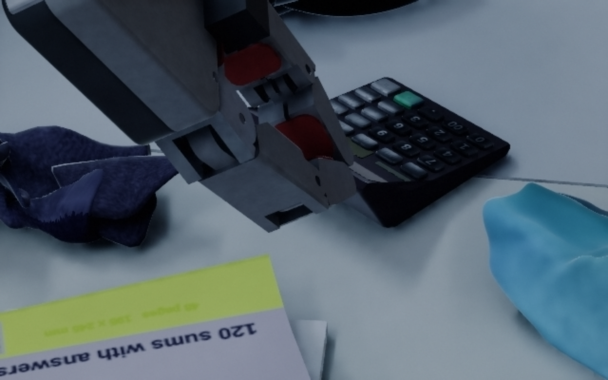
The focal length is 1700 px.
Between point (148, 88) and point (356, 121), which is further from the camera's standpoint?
point (356, 121)

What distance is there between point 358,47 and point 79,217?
28.7 cm

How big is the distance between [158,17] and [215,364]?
259mm

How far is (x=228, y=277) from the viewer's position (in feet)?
3.30

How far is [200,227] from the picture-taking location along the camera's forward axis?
1.09 m

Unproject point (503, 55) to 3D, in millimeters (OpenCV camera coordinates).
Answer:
(145, -98, 1236)

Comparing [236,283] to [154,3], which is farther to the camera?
[236,283]

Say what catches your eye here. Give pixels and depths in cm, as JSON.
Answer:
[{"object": "dark calculator", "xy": [395, 162], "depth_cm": 109.9}, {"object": "dark blue cloth", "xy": [75, 194], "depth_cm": 107.6}]

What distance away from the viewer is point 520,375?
976 mm

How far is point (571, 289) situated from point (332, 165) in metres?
0.16

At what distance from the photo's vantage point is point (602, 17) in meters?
1.27

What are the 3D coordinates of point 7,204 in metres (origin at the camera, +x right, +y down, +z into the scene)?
(-0.192, 0.009, 1.097)

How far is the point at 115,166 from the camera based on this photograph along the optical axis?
1086mm

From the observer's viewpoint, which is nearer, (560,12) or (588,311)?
(588,311)

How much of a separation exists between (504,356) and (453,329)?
3.7 cm

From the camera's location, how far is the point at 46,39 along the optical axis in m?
0.72

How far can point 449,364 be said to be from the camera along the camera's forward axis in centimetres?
98.6

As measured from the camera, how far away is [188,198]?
1.12 metres
